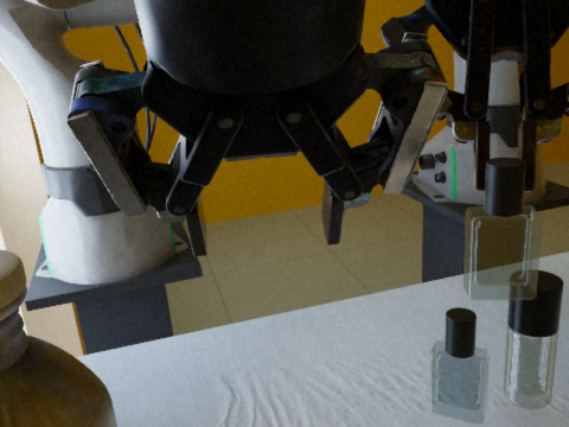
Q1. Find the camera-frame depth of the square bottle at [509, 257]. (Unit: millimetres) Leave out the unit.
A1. 302

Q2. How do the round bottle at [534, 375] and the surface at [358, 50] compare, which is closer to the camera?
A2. surface at [358, 50]

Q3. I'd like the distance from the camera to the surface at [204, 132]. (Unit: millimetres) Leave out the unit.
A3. 202

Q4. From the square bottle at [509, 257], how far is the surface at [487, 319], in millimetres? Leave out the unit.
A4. 226

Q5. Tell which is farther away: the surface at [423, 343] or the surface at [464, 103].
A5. surface at [423, 343]

